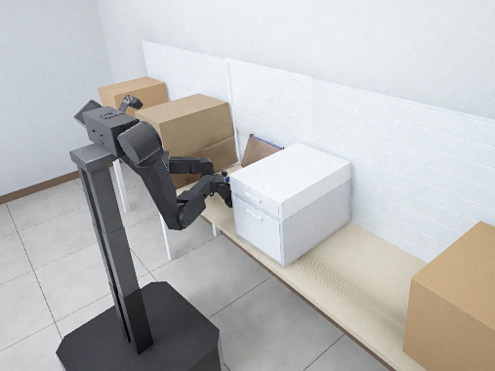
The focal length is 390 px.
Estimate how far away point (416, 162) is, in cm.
146.6
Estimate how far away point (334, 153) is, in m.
1.792
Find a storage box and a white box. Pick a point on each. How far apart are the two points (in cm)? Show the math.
Storage box: at (280, 192), depth ≈ 151.9 cm
White box: at (317, 226), depth ≈ 167.3 cm
Difference across the image ≈ 23.5 cm
Depth difference = 167.3 - 151.9 = 15.4 cm
Straight-line distance = sqrt(difference across the image^2 + depth difference^2) = sqrt(23.5^2 + 15.4^2) = 28.1 cm
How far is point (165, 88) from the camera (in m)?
2.971
